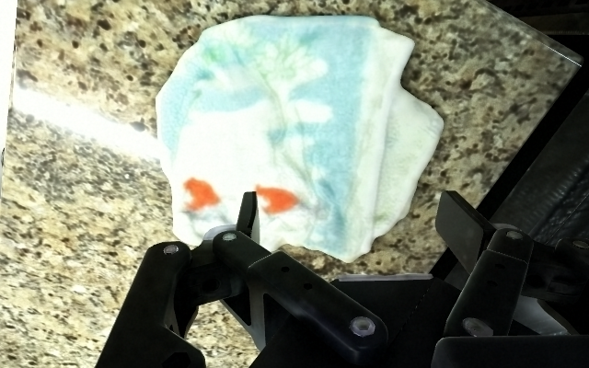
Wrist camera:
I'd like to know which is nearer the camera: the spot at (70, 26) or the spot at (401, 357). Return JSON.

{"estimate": "spot at (401, 357)"}

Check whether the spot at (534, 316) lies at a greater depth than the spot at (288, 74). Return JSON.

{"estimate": true}

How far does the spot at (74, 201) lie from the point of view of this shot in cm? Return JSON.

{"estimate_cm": 28.6}

